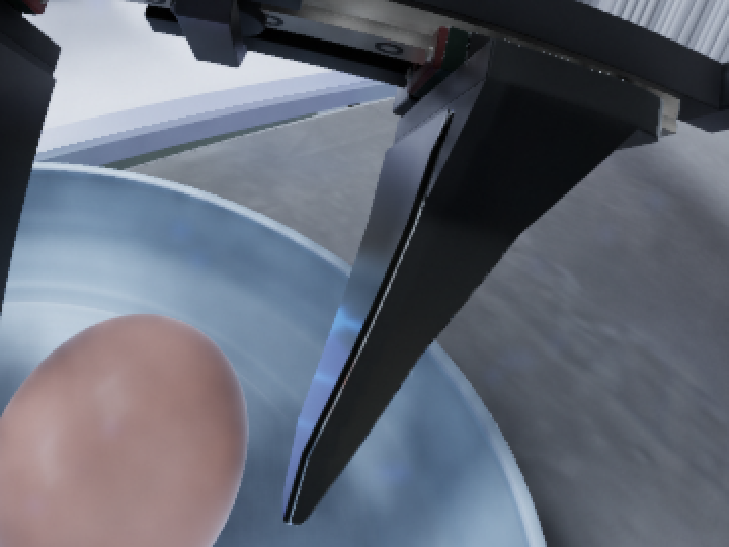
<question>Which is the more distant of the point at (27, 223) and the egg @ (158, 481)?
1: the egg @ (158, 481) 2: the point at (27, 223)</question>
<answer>2</answer>
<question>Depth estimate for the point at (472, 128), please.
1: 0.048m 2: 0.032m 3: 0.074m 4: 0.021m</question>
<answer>3</answer>
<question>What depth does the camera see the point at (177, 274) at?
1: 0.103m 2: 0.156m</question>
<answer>2</answer>
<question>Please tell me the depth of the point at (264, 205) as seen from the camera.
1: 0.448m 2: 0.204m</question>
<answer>2</answer>
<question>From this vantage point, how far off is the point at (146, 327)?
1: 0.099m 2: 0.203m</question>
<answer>1</answer>
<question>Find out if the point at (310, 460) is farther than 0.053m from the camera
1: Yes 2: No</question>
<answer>1</answer>
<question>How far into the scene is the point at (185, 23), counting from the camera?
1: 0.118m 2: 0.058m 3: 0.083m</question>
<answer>3</answer>
